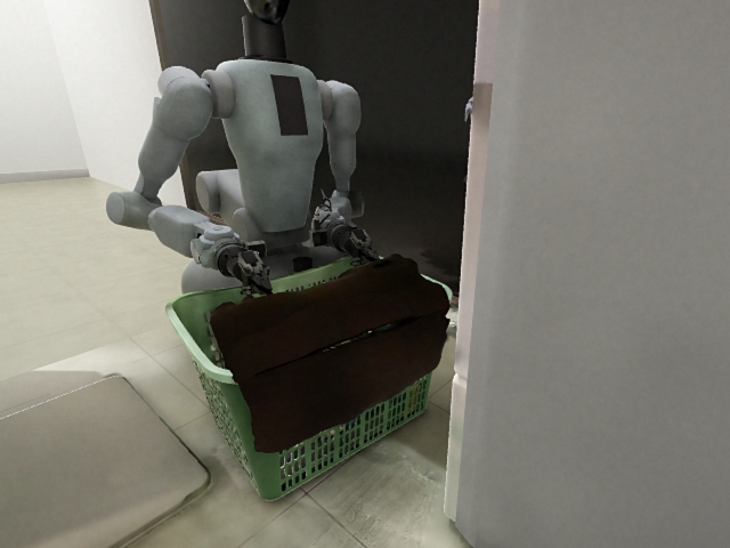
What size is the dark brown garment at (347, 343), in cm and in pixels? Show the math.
Actual size ~ 43.7 cm
Edge pixels: (235, 383), (449, 307)
Size in pixels = sqrt((449 - 235)**2 + (383 - 307)**2) = 227 px
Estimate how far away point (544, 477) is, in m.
0.570
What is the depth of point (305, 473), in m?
0.853
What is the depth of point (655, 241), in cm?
40.3
